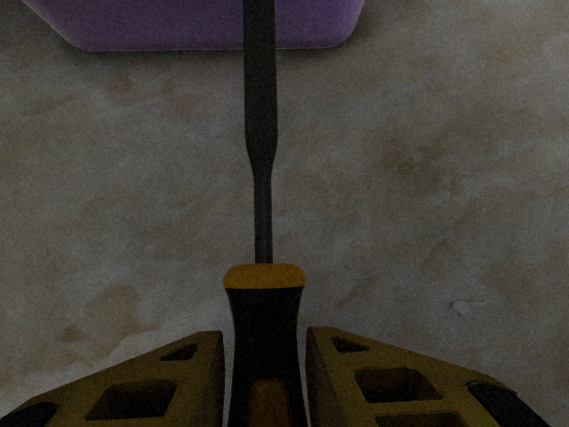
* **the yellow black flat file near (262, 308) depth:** 9.1 centimetres
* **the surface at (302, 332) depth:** 20.7 centimetres
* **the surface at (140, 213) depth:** 21.3 centimetres
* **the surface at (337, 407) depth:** 6.4 centimetres
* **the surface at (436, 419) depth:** 6.2 centimetres
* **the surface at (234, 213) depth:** 21.3 centimetres
